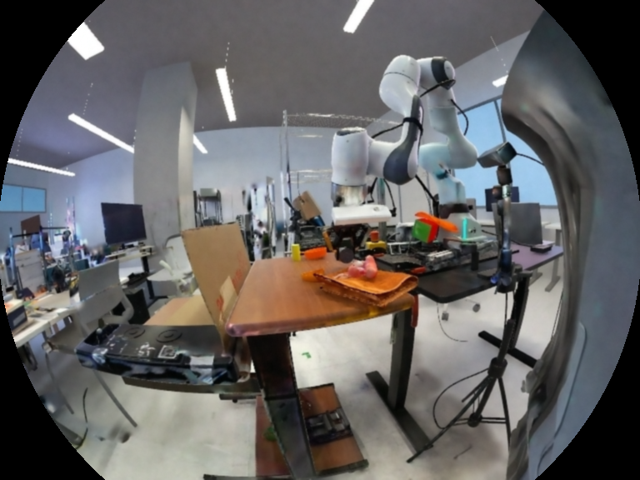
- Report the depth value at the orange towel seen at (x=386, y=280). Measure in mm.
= 446
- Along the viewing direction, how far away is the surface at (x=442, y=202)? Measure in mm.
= 739
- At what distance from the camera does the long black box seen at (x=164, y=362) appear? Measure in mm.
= 297
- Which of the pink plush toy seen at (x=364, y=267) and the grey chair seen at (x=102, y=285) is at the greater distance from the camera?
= grey chair
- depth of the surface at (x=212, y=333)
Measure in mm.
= 428
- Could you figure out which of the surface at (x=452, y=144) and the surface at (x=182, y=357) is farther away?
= surface at (x=452, y=144)
